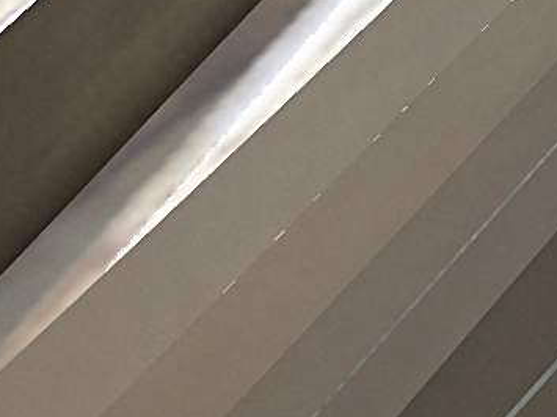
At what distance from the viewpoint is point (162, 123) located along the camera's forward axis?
25.5 cm

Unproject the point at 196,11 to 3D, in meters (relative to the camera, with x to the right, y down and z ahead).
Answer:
(-0.007, -0.017, 0.259)

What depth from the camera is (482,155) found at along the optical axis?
298 mm

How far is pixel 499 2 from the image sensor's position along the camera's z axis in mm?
291

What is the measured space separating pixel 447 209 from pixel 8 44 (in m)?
0.074

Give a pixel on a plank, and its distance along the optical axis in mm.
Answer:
[480, 275], 305 mm

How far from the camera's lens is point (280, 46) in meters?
0.264

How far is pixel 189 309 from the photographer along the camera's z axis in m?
0.251

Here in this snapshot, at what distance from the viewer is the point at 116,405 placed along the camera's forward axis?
0.244m

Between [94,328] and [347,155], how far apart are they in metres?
0.040

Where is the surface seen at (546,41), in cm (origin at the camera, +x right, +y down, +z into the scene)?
(2.7, -1.7, 30.4)

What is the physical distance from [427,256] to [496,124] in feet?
0.051

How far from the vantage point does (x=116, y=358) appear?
0.794ft

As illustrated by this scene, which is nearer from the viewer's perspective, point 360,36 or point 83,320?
point 83,320

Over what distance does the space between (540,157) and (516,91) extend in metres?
0.013

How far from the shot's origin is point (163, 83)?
0.841ft

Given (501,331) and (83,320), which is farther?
(501,331)
